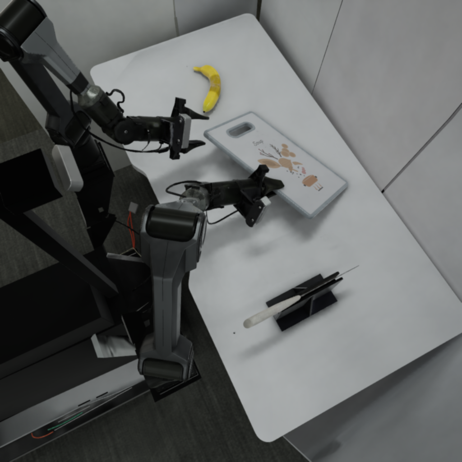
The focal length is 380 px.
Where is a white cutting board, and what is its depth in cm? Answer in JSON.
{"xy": [271, 148], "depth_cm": 105.4}
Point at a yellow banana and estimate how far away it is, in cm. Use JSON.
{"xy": [216, 84], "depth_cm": 115.6}
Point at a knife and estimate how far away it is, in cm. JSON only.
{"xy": [249, 322], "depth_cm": 78.3}
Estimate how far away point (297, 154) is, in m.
1.07
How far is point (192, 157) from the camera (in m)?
1.10
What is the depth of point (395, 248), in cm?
99.8
